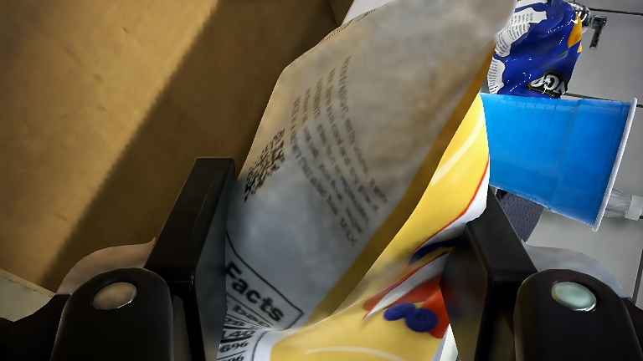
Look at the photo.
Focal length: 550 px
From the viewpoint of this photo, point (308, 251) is 87 mm away.
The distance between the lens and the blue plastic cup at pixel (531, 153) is 355 mm.
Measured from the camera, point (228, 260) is 93 mm away.
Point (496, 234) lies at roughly 79 mm from the camera.
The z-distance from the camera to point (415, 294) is 105 mm.
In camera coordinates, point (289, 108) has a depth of 97 mm.
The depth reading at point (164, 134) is 370 mm.
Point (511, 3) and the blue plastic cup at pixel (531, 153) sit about 304 mm from each other.
